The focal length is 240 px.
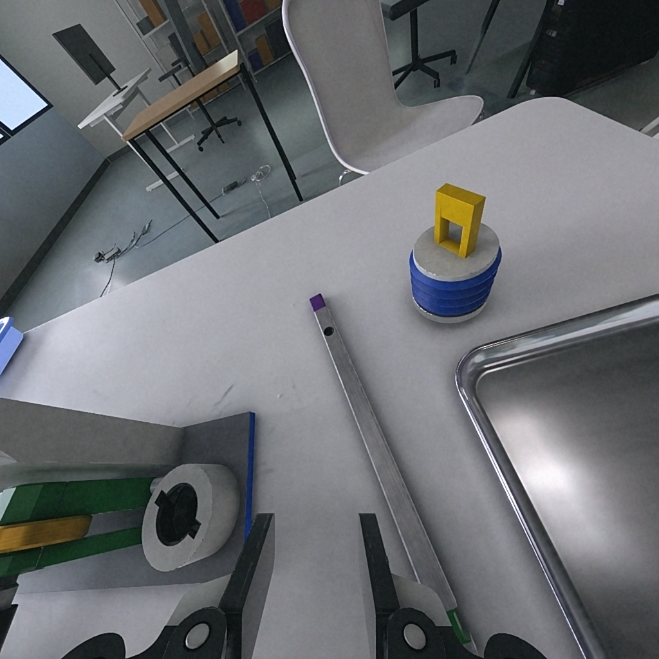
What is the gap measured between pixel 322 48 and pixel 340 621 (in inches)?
47.21

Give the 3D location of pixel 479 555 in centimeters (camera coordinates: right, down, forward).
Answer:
(8.3, 12.5, 13.5)

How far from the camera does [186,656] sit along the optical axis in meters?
0.051

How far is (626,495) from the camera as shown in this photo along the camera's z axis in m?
0.126

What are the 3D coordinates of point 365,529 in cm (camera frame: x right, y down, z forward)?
(1.3, 7.2, 8.8)

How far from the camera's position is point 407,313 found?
220mm

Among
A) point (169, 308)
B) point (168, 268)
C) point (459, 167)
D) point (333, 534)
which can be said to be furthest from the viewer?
point (168, 268)

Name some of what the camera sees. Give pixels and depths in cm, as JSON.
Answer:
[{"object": "bellows", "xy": [449, 250], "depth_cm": 15.8}, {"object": "beam", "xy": [421, 549], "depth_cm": 13.6}]

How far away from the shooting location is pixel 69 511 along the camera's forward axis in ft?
0.511

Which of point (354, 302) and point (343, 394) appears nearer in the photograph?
point (343, 394)

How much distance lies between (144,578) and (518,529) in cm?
25.4

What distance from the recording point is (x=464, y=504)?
0.147 m

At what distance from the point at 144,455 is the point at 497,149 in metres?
0.463

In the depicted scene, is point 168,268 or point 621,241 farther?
point 168,268

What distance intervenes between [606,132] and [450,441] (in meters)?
0.340

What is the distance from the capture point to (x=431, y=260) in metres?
0.159

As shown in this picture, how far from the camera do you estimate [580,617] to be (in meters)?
0.112

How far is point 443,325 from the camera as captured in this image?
0.668 ft
